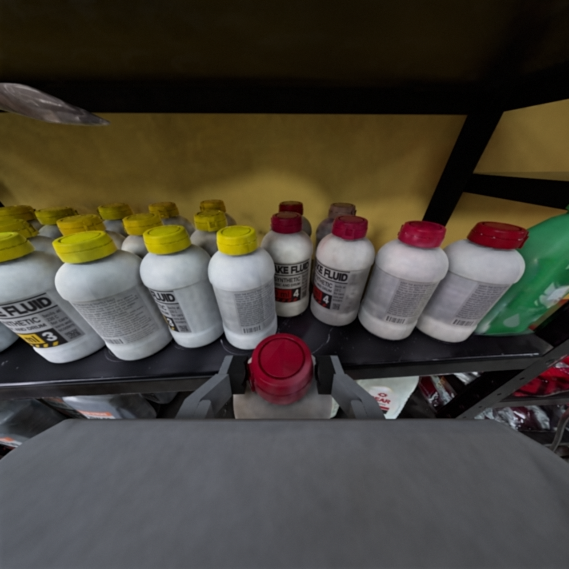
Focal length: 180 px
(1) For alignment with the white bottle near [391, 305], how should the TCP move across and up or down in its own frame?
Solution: right by 139mm / down by 13mm
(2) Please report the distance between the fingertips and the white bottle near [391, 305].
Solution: 176mm
